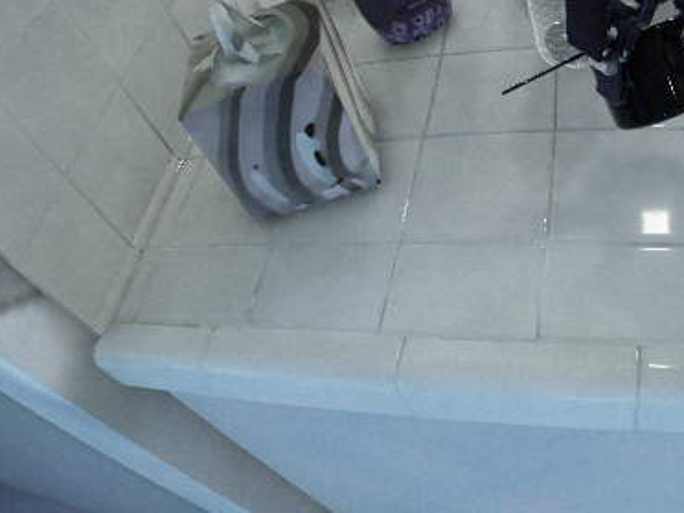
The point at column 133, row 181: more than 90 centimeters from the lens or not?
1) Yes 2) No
2
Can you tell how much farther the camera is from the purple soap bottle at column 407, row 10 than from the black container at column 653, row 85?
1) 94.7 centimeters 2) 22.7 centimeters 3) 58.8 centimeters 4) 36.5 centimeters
2
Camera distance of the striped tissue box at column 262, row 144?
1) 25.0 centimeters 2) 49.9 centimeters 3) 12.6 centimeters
2
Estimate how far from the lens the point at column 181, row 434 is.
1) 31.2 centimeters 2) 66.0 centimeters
2
